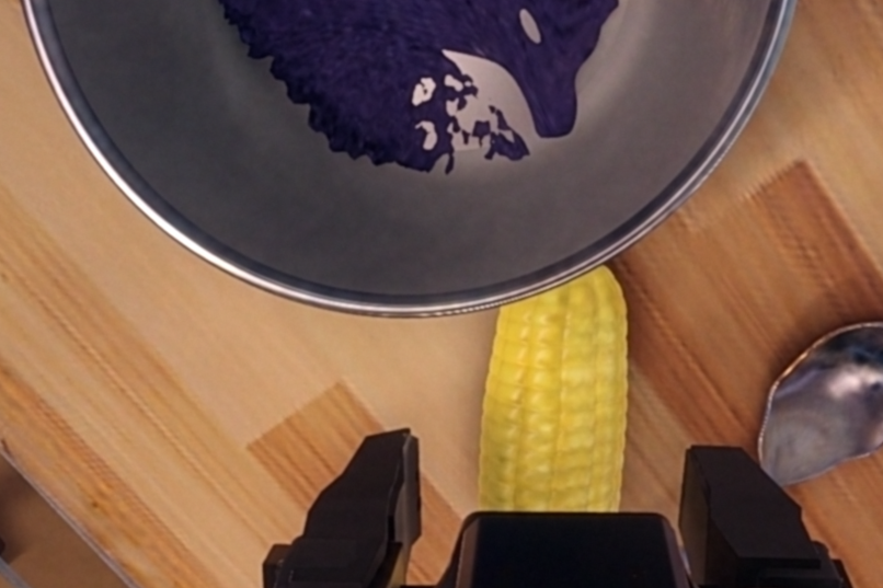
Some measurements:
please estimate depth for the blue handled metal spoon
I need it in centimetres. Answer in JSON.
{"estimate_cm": 22.1}

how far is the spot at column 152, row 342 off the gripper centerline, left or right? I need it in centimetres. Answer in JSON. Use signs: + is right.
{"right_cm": -9.4}

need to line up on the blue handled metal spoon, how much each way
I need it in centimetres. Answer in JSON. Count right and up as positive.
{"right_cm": 6.3, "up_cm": 0.9}

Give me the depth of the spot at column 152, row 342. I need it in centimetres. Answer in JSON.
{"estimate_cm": 21.6}

